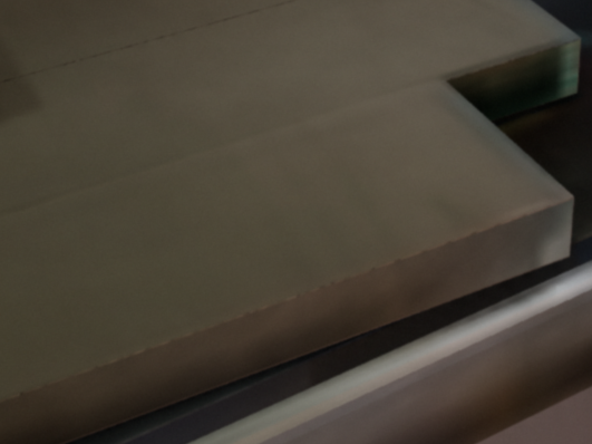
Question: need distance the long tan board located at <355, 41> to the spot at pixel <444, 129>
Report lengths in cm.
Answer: 5.9 centimetres

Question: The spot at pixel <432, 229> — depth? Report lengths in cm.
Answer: 38.8 centimetres

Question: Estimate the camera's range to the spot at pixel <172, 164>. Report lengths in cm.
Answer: 41.9 centimetres

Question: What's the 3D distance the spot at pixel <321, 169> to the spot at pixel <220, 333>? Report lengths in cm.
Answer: 7.0 centimetres

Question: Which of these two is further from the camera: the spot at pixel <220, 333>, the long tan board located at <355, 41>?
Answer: the long tan board located at <355, 41>

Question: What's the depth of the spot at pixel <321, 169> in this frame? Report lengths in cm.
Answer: 41.3 centimetres

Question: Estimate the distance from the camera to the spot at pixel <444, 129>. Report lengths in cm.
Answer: 42.5 centimetres

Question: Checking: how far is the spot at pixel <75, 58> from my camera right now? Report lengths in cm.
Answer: 47.0 centimetres

